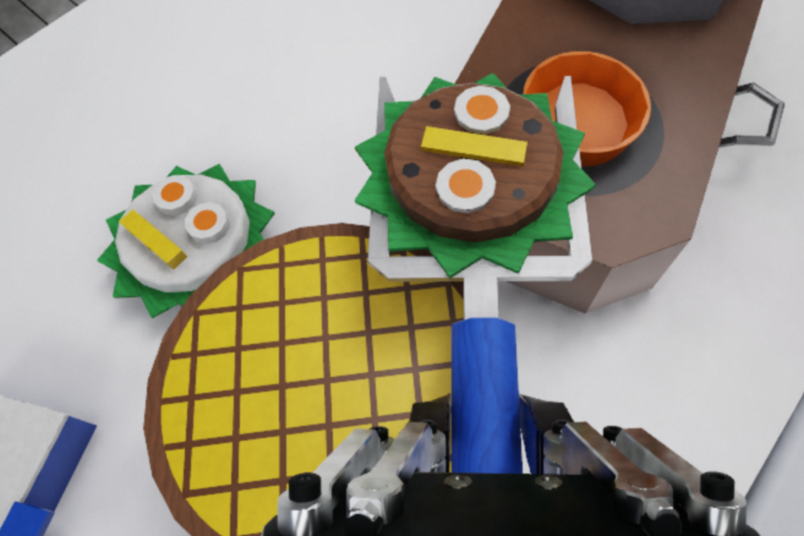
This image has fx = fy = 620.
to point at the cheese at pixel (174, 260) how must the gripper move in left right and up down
left 17.3 centimeters / up 4.2 centimeters

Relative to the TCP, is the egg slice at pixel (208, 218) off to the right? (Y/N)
N

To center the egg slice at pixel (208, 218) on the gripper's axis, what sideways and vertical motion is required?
left 15.8 centimeters / up 6.6 centimeters

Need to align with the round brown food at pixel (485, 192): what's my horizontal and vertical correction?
right 0.1 centimeters / up 7.8 centimeters

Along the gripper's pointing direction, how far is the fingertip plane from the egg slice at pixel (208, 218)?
13.9 centimeters

